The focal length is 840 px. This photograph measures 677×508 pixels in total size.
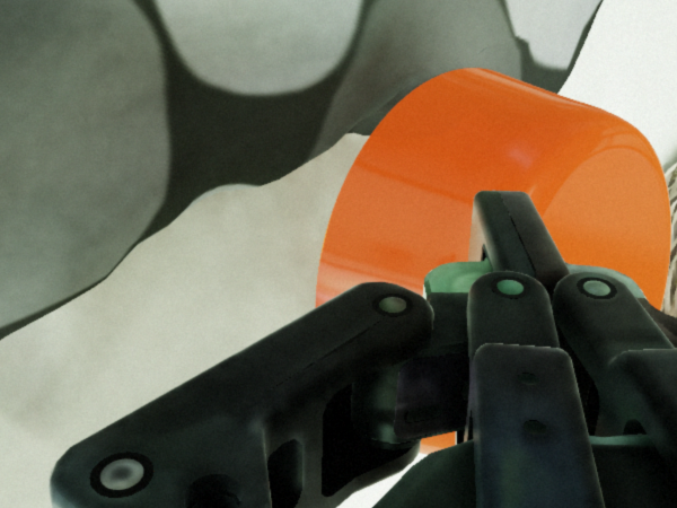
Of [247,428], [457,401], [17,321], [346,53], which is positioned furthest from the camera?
[346,53]

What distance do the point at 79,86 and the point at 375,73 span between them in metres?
0.089

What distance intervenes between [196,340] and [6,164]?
0.103m

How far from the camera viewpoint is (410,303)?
121mm

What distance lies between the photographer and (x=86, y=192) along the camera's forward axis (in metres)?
0.179

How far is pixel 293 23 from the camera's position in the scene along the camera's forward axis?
8.39 inches

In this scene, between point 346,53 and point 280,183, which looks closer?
point 346,53

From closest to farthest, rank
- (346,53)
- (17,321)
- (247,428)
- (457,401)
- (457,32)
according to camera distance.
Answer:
(247,428) < (457,401) < (17,321) < (346,53) < (457,32)

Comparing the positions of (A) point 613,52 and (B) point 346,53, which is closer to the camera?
(B) point 346,53

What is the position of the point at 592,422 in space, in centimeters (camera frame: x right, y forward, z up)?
(3.9, 13.0, -2.6)

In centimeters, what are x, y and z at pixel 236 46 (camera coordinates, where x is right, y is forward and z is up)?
(-2.4, 20.1, 4.9)

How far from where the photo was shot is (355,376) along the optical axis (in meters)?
0.113

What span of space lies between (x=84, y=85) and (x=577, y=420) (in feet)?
0.400

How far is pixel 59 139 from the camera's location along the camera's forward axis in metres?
0.171

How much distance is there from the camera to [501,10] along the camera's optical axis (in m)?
0.263

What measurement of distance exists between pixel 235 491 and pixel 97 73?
11.0 cm

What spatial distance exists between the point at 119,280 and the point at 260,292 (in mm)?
43

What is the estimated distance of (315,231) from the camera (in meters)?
0.268

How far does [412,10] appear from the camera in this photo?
9.29 inches

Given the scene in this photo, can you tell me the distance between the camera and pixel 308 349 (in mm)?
110

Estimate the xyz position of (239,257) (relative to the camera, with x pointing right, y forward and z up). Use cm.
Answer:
(-3.0, 25.9, -0.1)

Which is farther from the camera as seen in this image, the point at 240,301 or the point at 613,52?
the point at 613,52

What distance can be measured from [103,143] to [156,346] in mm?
87
